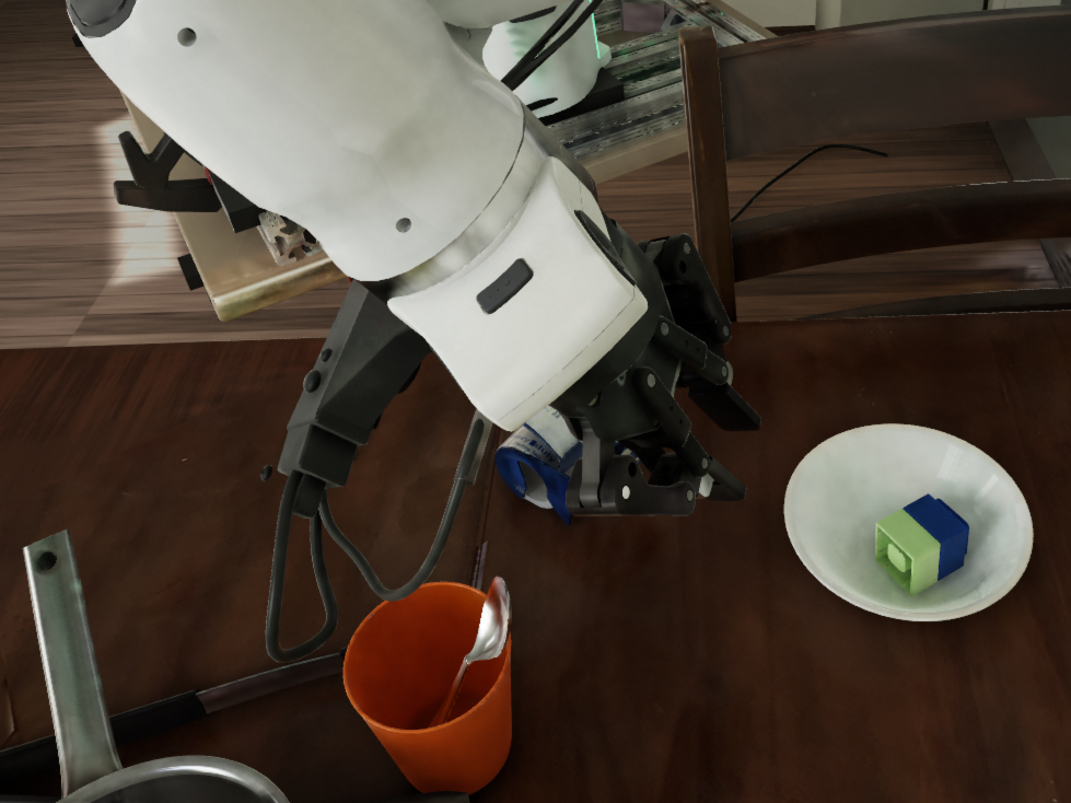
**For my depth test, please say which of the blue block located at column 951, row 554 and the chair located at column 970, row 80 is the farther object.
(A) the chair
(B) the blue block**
(A) the chair

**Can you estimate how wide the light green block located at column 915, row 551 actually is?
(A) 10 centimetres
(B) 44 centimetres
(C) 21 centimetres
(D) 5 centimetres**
(D) 5 centimetres

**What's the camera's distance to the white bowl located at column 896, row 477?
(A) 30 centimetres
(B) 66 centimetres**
(B) 66 centimetres

